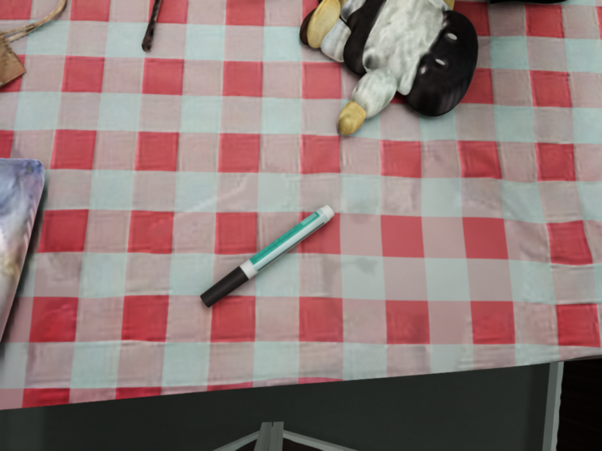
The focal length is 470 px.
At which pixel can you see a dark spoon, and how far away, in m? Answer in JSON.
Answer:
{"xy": [145, 43], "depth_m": 0.484}

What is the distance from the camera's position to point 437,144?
1.558ft

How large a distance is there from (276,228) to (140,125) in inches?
6.77

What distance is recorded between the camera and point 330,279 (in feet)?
1.45

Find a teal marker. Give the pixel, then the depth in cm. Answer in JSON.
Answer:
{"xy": [298, 235], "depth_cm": 43.5}

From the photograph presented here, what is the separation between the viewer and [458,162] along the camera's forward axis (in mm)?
472

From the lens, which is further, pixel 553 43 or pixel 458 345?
pixel 553 43

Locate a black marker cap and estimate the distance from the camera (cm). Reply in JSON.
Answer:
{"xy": [210, 295], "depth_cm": 42.0}

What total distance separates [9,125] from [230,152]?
0.722ft

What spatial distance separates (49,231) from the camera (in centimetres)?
44.2

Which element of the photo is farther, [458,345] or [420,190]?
[420,190]

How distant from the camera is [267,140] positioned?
469mm

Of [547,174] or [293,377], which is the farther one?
[547,174]

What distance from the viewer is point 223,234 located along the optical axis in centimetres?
44.7

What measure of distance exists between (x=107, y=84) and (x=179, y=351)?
277mm

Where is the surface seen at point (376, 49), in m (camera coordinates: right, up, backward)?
(0.074, 0.173, -0.457)

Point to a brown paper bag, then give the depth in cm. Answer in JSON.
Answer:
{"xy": [16, 69], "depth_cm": 47.4}

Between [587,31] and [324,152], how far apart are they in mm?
322

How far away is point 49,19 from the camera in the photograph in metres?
0.48

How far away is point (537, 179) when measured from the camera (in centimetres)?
47.1

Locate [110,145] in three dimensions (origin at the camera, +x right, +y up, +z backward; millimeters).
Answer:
(-188, 79, -462)
